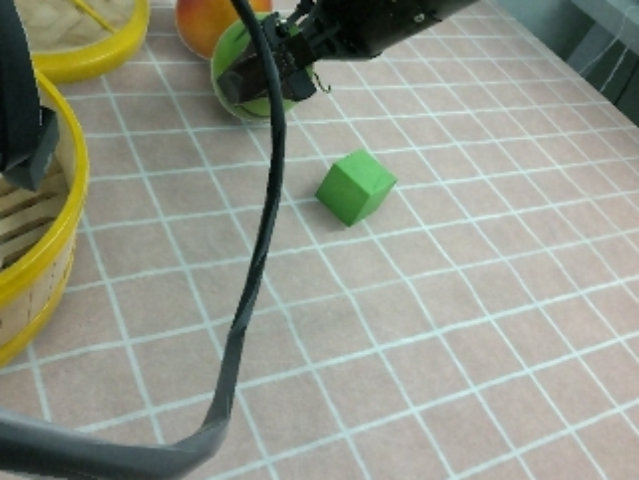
[request] what depth is the green cube @ (347, 194) at
[A] 24.1 cm
[B] 45.3 cm
[reply] [B]
[request] What's the as-the-crow-flies distance from the point at (428, 202) to the green cube @ (347, 194)?
[A] 5.0 cm
[B] 9.0 cm
[reply] [B]
[request] Is the gap between the camera and the point at (428, 202) smaller than 90 cm?
[A] Yes
[B] No
[reply] [A]
[request] Straight-line distance, the point at (297, 467) to the point at (446, 311)?
[A] 15.7 cm
[B] 27.4 cm
[C] 83.1 cm
[D] 47.7 cm
[reply] [A]
[request] How far is the point at (446, 311) from me, looking through this camera?
[A] 22.2 cm
[B] 44.5 cm
[C] 5.5 cm
[D] 11.1 cm
[reply] [B]
